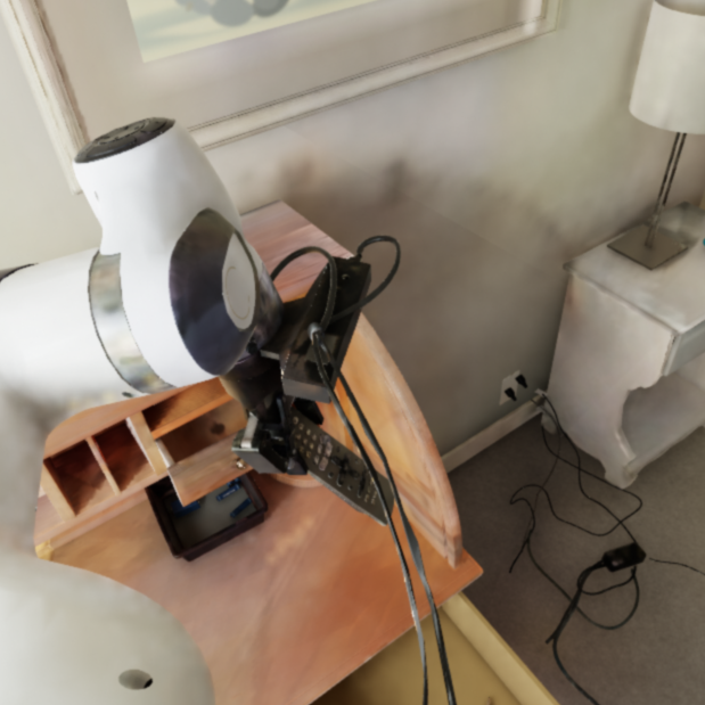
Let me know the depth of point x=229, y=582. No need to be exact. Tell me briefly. Somewhere near 105 cm.
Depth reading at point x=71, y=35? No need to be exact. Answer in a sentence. It's about 82 cm away.
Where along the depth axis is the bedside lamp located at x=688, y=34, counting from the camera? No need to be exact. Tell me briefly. 131 cm from the camera.
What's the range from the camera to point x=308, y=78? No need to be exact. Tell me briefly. 104 cm or so.
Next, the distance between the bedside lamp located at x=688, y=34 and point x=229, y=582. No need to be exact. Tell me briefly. Around 137 cm.
